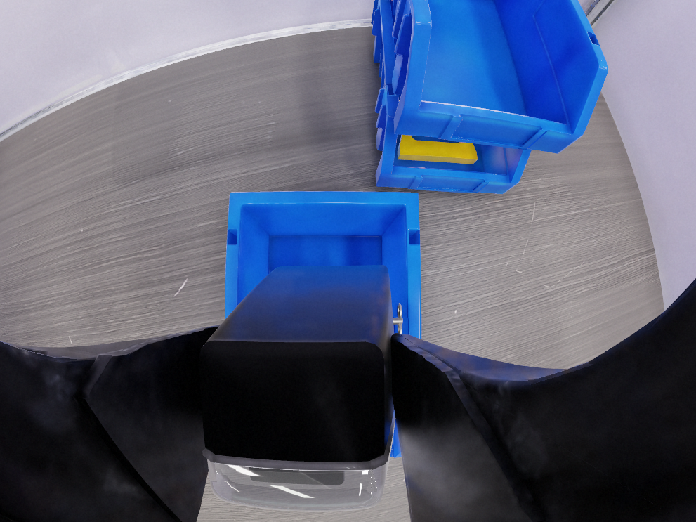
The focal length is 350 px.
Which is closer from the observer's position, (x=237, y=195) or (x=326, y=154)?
(x=237, y=195)

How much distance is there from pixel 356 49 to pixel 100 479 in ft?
1.64

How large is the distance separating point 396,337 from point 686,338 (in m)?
0.09

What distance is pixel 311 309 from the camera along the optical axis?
0.320 ft

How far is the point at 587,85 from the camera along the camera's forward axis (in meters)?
0.20

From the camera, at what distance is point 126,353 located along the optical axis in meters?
0.05

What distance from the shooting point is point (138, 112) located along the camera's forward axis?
1.284 feet

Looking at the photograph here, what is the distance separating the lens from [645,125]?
0.41 m

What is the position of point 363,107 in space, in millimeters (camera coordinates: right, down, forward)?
(19, -189, 403)

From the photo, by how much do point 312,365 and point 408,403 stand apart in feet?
0.11

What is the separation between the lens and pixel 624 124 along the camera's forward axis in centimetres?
45.4

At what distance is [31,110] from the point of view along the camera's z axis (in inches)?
15.83

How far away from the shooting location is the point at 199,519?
1.060 feet

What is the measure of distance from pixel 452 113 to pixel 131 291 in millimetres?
384

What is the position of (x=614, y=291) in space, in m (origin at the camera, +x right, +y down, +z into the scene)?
(0.373, 0.042, 0.388)

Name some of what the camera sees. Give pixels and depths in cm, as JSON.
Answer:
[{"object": "yellow wedge shaped block", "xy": [424, 149], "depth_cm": 37.9}, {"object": "black container", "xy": [331, 376], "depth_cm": 6.2}]

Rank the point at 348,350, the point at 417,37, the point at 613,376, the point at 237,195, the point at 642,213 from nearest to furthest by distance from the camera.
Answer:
the point at 613,376 < the point at 348,350 < the point at 417,37 < the point at 237,195 < the point at 642,213

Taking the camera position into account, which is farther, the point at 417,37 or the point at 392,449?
the point at 392,449
